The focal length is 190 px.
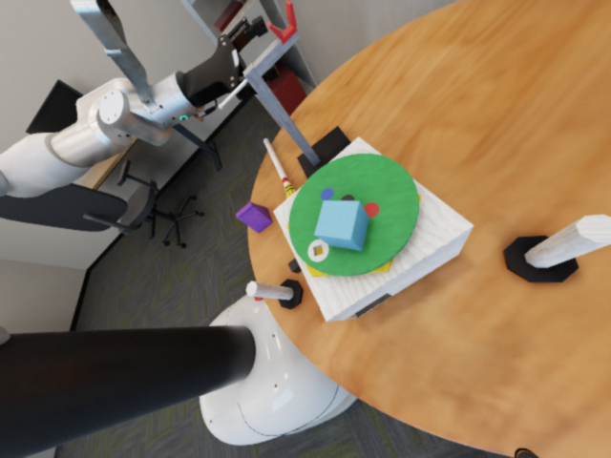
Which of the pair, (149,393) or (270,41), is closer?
(149,393)

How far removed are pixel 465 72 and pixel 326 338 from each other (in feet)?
1.309

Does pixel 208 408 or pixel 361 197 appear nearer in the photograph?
pixel 361 197

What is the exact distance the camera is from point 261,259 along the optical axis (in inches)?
13.25

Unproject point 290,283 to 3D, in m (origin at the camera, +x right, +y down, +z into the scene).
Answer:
(-0.022, 0.080, 0.281)

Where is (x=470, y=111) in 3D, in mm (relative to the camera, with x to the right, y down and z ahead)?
(208, -149, 243)

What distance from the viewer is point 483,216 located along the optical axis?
0.655ft

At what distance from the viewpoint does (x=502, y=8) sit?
0.270 metres

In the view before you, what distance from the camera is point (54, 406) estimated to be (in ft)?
0.932

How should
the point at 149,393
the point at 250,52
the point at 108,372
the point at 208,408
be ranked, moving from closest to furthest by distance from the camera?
the point at 108,372
the point at 149,393
the point at 208,408
the point at 250,52

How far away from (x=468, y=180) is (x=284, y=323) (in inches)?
11.41

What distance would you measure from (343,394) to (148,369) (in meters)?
0.616

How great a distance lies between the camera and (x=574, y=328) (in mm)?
147

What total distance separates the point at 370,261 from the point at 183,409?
1843 millimetres

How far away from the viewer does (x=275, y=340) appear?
623 mm

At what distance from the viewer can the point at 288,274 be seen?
29.6 centimetres

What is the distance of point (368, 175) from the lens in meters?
0.175
